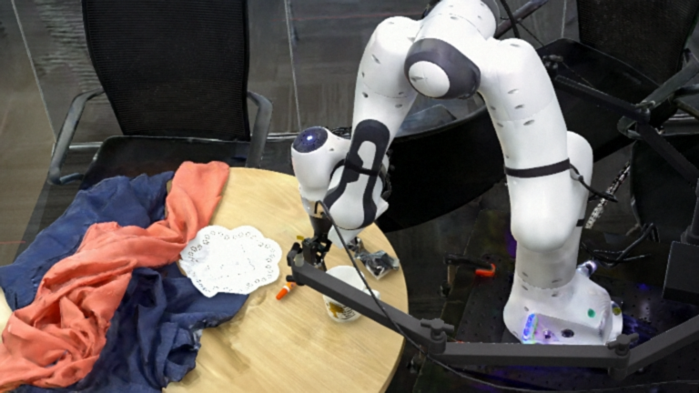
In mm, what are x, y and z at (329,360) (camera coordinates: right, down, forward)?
(-42, 335, 2290)

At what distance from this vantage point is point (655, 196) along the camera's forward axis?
2915 mm

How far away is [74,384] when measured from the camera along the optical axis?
2.28 m

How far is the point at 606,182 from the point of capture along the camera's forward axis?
11.978 feet

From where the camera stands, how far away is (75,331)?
2.26 m

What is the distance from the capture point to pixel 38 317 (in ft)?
7.58

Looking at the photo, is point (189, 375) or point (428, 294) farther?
point (428, 294)

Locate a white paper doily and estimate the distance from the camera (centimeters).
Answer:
(225, 253), 250.5 centimeters

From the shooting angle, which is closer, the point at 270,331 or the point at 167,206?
the point at 270,331

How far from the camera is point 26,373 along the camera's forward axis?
2231 millimetres

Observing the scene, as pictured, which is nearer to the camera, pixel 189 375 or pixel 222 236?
pixel 189 375

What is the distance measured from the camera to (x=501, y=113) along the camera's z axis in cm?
178.8

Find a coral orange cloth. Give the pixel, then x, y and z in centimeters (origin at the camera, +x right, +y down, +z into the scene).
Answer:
[43, 337], at (-61.6, 28.5, 225.9)

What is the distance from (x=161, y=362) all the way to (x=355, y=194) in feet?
1.92

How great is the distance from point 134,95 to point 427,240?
1011 millimetres

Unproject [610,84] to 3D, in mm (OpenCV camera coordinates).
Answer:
(758, -327, 3264)

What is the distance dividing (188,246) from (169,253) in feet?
0.19

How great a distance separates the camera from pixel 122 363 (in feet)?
7.57

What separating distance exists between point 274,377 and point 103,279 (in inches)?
17.11
